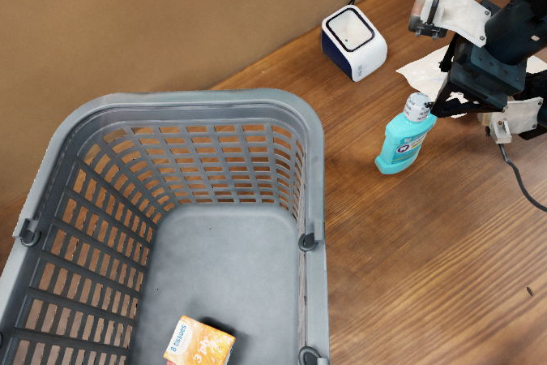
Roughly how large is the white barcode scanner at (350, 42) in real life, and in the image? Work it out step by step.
Real span ≈ 13.8 cm
Edges: (329, 16), (374, 70)
Apparent span = √((374 − 329)² + (70 − 16)²) = 70 px
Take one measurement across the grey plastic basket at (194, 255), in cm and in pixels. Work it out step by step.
Real span ≈ 30.3 cm
Edges: (14, 230), (324, 230)
Apparent span = 324 − 14 = 310 px
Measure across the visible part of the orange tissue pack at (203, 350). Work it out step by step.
Real span ≈ 7.6 cm
Edges: (171, 337), (227, 361)
Apparent span = √((227 − 171)² + (361 − 337)²) = 61 px
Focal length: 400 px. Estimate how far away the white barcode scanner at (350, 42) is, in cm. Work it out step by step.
Distance from the camera = focal length × real span / apparent span = 400 × 13.8 / 70 = 78.9 cm
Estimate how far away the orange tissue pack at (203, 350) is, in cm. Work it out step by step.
Distance from the camera = focal length × real span / apparent span = 400 × 7.6 / 61 = 49.8 cm
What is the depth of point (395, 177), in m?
0.668
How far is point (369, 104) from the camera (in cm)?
75.4
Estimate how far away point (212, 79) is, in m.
0.824
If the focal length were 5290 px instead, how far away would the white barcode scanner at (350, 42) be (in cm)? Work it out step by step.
Distance from the camera = focal length × real span / apparent span = 5290 × 13.8 / 70 = 1042.9 cm
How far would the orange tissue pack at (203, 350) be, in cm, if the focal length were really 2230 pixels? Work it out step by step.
Distance from the camera = focal length × real span / apparent span = 2230 × 7.6 / 61 = 277.8 cm
